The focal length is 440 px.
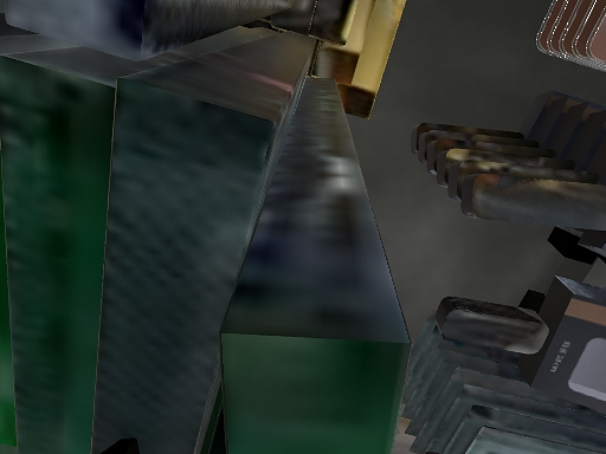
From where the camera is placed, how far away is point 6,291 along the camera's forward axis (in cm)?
10.3

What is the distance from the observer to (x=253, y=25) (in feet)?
1.135

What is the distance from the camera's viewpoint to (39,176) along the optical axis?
0.072 m

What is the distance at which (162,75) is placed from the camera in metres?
0.063

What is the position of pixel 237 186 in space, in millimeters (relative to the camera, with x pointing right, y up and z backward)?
(-9, 6, -61)

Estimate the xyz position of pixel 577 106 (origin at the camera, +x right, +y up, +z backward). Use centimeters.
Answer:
(22.9, 10.0, -36.7)

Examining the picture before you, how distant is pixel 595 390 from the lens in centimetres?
31.0

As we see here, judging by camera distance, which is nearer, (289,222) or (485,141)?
(289,222)

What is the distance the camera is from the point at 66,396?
0.316ft

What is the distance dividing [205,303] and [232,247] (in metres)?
0.012

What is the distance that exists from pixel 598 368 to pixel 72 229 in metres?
0.346

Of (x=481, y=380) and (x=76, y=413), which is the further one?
(x=481, y=380)

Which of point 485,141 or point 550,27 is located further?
point 485,141

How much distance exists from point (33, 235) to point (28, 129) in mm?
20

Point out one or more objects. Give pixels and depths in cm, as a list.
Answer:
- box (225, 144): 5.9 cm

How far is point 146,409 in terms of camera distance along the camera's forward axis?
0.274 ft

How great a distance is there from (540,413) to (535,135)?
0.238m

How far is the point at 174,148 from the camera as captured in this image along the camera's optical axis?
5.9cm
